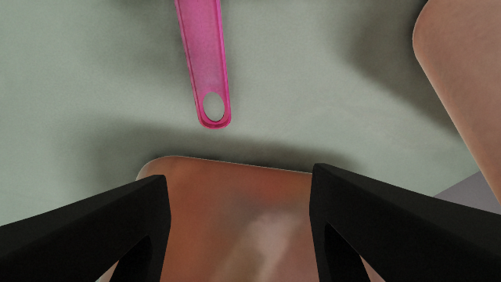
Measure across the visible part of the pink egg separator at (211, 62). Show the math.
Actual size ≈ 2.3 cm
Endpoints: (187, 65), (226, 61)
Size in pixels = √((226 - 187)² + (65 - 61)²) = 39 px
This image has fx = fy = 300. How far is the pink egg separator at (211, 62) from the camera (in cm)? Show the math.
Distance from the camera = focal length × actual size / size in pixels = 300 × 2.3 / 39 = 17.7 cm
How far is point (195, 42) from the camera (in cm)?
17.3
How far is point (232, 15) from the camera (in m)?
0.166
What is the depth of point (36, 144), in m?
0.224
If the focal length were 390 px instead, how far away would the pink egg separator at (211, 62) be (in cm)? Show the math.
Distance from the camera = focal length × actual size / size in pixels = 390 × 2.3 / 39 = 23.0 cm
